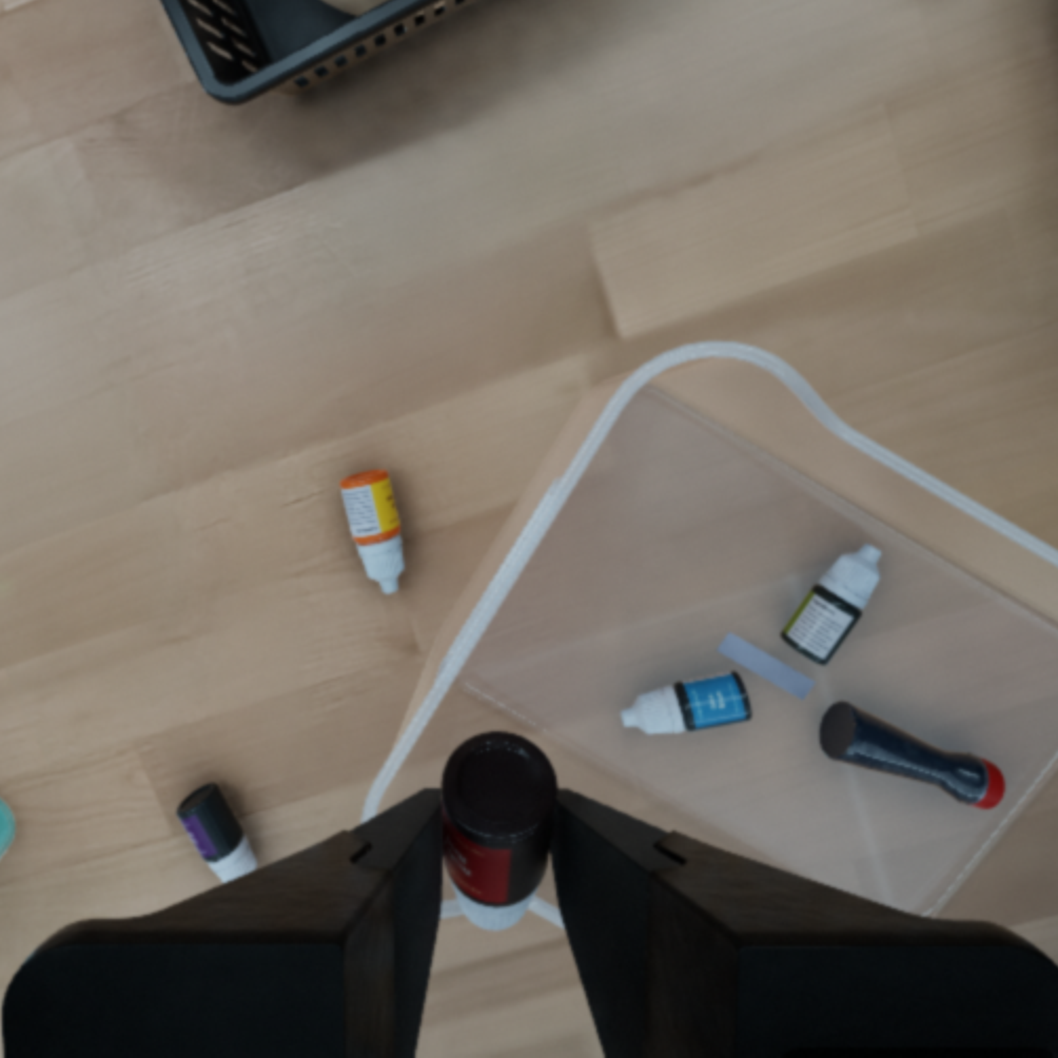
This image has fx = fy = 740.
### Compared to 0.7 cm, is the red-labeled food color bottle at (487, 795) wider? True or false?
True.

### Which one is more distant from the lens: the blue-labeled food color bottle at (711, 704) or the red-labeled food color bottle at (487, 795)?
The blue-labeled food color bottle sits farther back.

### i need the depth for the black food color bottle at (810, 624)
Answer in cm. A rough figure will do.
Roughly 27 cm from the viewpoint.

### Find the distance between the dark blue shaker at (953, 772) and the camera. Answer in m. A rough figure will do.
It's about 0.27 m away.

